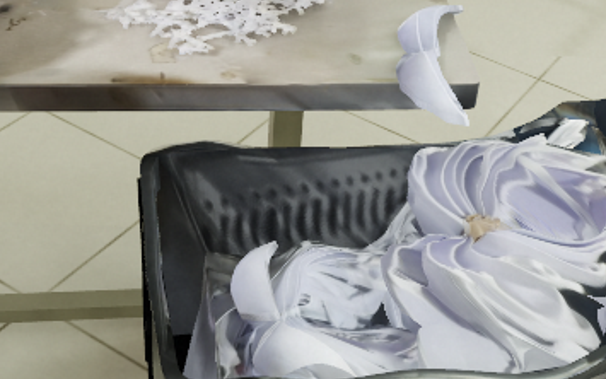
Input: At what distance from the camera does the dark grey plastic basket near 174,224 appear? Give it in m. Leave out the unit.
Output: 1.195
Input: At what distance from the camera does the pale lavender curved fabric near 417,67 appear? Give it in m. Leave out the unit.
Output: 1.068
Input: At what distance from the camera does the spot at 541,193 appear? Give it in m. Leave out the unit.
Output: 1.111
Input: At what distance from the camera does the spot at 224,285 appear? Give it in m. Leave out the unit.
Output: 1.189
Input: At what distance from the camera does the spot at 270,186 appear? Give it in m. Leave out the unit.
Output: 1.180
